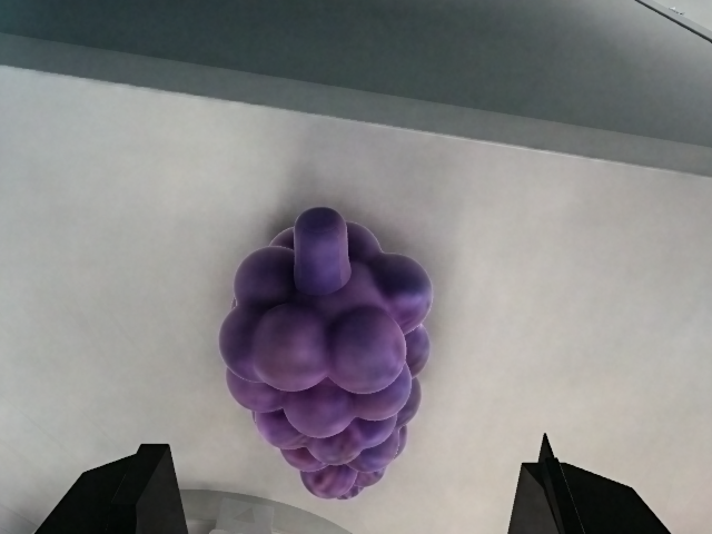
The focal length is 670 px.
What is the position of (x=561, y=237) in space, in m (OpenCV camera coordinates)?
(0.043, -0.006, 0.141)

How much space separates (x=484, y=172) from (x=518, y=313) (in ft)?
0.118

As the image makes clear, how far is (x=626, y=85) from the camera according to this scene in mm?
197

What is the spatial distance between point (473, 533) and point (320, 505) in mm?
45

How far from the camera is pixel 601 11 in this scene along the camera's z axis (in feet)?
1.020

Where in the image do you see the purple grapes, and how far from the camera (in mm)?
[333, 314], 114 mm

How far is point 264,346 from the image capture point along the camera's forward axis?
0.362ft

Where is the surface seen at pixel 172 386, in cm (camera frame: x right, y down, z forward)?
(-4.4, 2.9, 16.3)

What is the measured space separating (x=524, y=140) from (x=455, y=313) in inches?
1.62

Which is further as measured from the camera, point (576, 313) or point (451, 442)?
point (451, 442)

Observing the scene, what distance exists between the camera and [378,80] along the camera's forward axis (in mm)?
158

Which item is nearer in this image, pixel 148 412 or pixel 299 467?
pixel 299 467

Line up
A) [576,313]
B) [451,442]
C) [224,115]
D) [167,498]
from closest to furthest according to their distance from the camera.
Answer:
[167,498] < [224,115] < [576,313] < [451,442]

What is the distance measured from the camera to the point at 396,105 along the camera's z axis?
0.139 metres

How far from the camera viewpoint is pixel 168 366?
6.28 inches

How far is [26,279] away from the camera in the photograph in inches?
5.76

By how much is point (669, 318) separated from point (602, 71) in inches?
3.51

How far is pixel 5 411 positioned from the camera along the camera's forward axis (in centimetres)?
16.7
